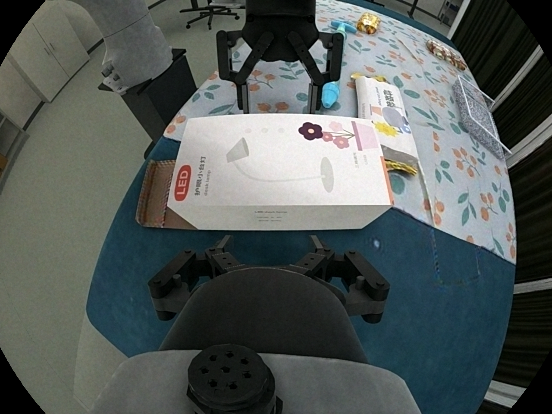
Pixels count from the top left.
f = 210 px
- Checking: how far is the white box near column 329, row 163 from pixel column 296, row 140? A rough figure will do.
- approximately 4cm
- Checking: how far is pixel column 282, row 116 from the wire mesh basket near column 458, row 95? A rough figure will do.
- approximately 54cm
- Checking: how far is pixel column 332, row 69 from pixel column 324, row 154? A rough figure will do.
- approximately 11cm
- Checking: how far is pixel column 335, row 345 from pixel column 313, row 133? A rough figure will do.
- approximately 18cm
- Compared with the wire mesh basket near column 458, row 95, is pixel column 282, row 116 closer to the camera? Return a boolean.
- true
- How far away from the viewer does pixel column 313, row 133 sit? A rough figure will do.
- approximately 19cm
